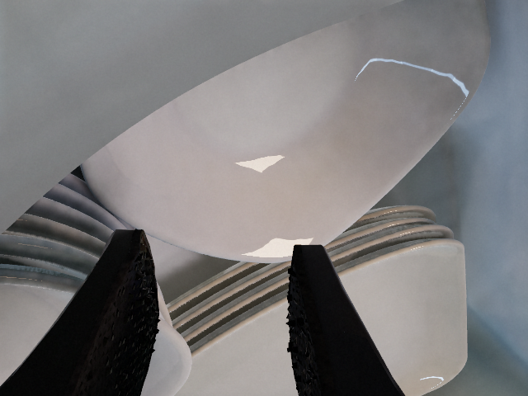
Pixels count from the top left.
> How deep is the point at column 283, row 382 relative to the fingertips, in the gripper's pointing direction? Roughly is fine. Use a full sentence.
The forward distance from the fingertips along the approach axis to the point at column 283, row 382 is 0.10 m.
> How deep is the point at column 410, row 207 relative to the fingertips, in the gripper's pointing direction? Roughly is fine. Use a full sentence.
The forward distance from the fingertips along the approach axis to the point at column 410, row 207 is 0.11 m.
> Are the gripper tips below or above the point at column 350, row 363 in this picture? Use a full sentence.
In the picture, the gripper tips are above the point at column 350, row 363.
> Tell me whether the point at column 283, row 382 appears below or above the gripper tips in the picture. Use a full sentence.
The point at column 283, row 382 appears below the gripper tips in the picture.
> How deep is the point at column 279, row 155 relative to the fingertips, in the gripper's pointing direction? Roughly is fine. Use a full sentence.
The forward distance from the fingertips along the approach axis to the point at column 279, row 155 is 0.09 m.
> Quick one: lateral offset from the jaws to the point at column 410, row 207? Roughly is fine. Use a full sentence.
To be in line with the point at column 410, row 207, the fingertips should slide 0.08 m to the right.
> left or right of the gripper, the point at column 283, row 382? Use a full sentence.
To grasp the point at column 283, row 382, the jaws have to slide right.
